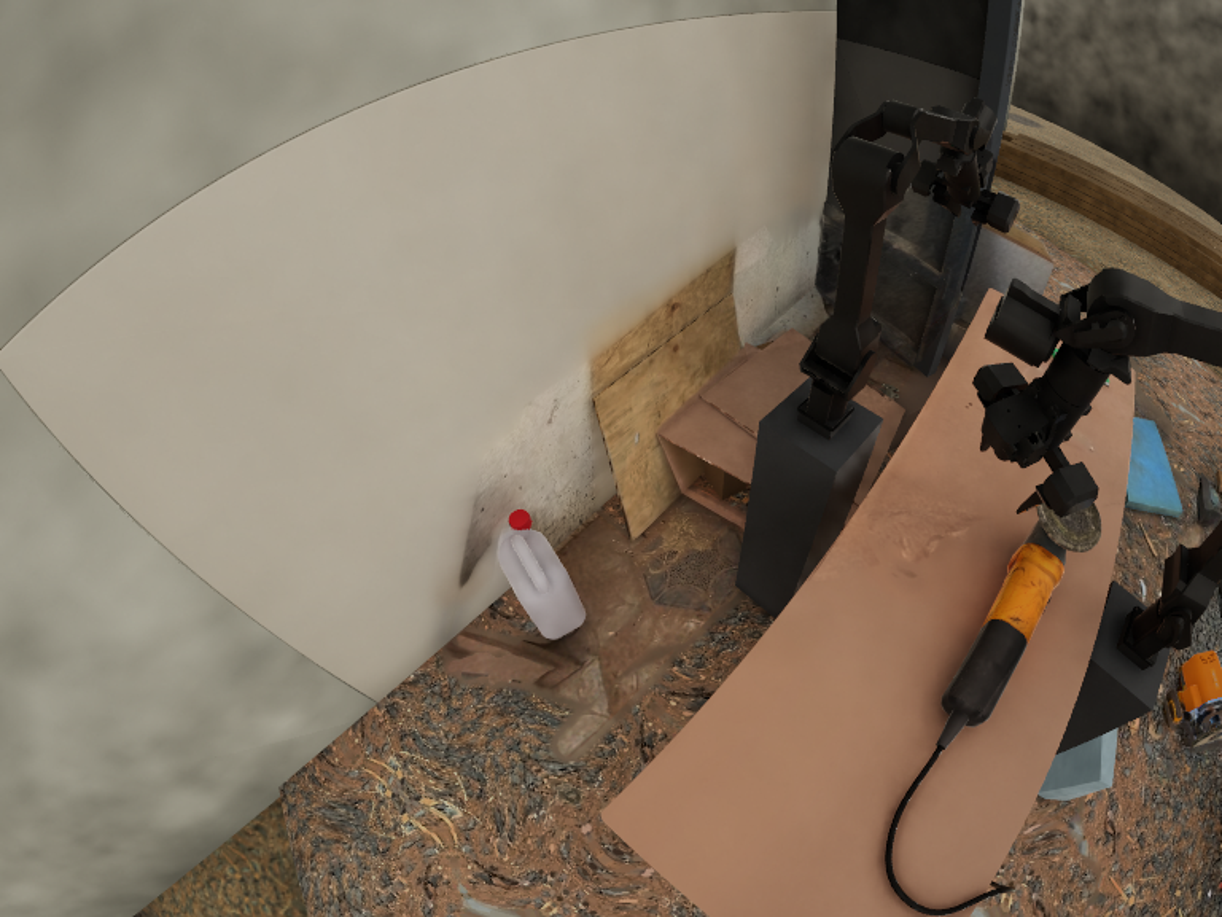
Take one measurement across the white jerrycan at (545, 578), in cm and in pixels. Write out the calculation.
True span ~ 10.5 cm
Edges: (517, 595), (564, 568)
Span in pixels = sqrt((564 - 517)**2 + (595 - 568)**2) = 54 px
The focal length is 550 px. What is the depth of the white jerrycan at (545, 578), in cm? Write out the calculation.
Distance from the camera = focal length * true span / span in pixels = 550 * 10.5 / 54 = 106.9 cm
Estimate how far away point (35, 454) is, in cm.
37.9
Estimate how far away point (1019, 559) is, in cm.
52.3
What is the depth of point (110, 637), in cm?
53.2
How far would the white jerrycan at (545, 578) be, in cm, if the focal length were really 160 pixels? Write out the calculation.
Distance from the camera = focal length * true span / span in pixels = 160 * 10.5 / 54 = 31.1 cm
